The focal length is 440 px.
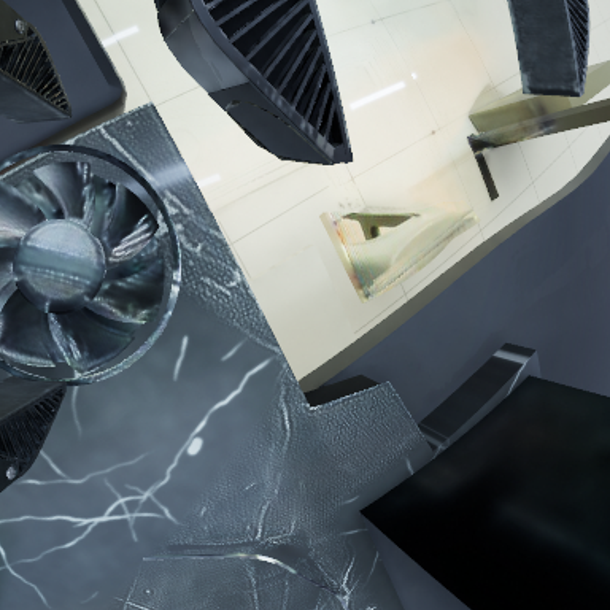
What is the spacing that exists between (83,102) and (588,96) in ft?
4.612

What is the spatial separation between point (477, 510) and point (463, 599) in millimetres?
70

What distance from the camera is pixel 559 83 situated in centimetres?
12.6

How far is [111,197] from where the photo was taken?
0.174 metres

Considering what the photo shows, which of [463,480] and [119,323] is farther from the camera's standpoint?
[463,480]

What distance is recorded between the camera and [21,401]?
0.411 feet

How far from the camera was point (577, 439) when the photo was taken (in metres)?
0.277

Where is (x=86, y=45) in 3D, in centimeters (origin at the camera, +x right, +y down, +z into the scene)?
(-38.8, -48.4, 63.0)

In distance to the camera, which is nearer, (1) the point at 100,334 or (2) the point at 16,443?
(2) the point at 16,443

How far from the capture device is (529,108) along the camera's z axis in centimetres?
115.1

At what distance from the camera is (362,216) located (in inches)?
34.70

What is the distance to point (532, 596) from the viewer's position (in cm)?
18.6

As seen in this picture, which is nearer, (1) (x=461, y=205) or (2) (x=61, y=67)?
(2) (x=61, y=67)

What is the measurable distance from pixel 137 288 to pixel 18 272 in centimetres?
5.2

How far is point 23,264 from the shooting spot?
0.461 feet

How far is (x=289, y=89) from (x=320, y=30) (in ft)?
0.043

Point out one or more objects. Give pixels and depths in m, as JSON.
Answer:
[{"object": "black cooling fan", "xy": [69, 262], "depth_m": 0.148}]

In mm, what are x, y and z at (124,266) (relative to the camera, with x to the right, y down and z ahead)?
(-80, -17, 181)
